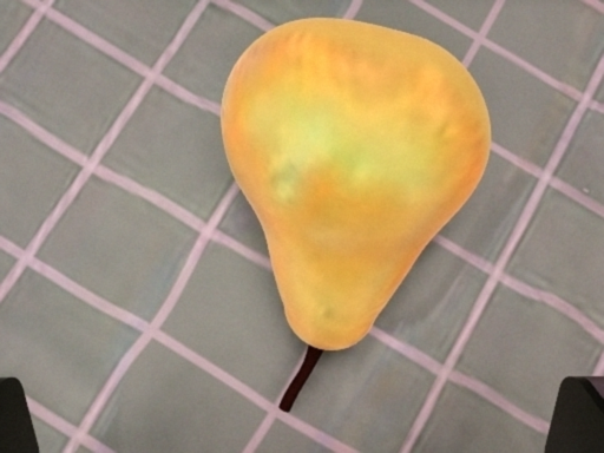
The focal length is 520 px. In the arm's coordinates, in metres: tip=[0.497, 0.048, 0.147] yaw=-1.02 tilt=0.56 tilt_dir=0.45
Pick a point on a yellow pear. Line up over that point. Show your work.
Yellow pear: pixel (376, 163)
Where the gripper would land: (280, 352)
Offset right in the image ≈ 0.019 m
Offset up in the image ≈ 0.047 m
Image right, in the arm's axes = (cos(yaw), sin(yaw)) = (cos(-1.02), sin(-1.02)) = (0.523, -0.852)
Image up, in the arm's axes = (-sin(yaw), cos(yaw)) = (0.852, 0.523)
Move = offset right × image right + offset up × image up = 0.019 × (0.523, -0.852) + 0.047 × (0.852, 0.523) = (0.050, 0.008) m
Target = tip + move = (0.497, 0.048) + (0.050, 0.008) = (0.547, 0.056) m
Length of the move = √(0.050² + 0.008²) = 0.051 m
Already lined up (within 0.02 m)? 0.051 ≥ 0.02, so no
